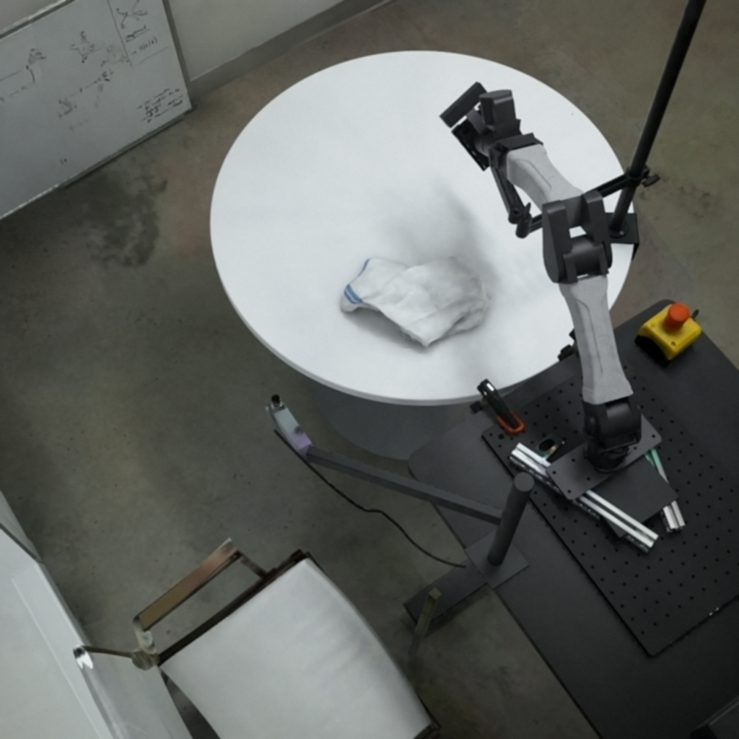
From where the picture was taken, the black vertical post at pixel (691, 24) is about 1.6 meters away.
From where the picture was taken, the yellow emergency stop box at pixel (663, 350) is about 1.8 meters away.
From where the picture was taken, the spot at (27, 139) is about 2.9 meters away.
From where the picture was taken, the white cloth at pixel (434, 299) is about 2.0 meters away.
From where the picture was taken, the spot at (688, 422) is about 1.8 meters away.
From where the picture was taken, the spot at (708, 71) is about 3.3 meters away.
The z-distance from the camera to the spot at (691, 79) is 3.2 meters.
